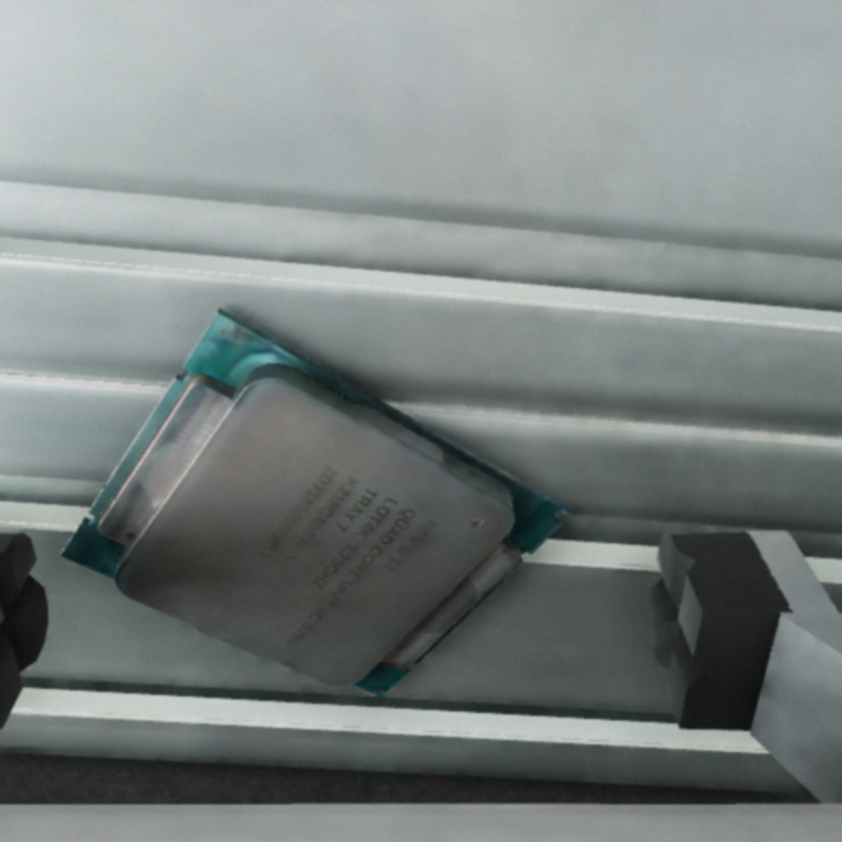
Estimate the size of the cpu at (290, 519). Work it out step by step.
Physical size ≈ 5.1 cm
Edge pixels: (138, 432), (463, 618)
Size in pixels = √((463 - 138)² + (618 - 432)²) = 374 px
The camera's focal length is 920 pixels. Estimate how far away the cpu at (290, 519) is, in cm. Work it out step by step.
Distance = focal length · physical size / size in pixels = 920 · 5.1 / 374 = 12.5 cm
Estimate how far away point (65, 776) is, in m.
0.149
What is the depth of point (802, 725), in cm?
9.9
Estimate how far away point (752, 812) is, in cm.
6.7
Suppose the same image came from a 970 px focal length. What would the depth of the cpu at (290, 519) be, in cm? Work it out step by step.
Distance = focal length · physical size / size in pixels = 970 · 5.1 / 374 = 13.2 cm
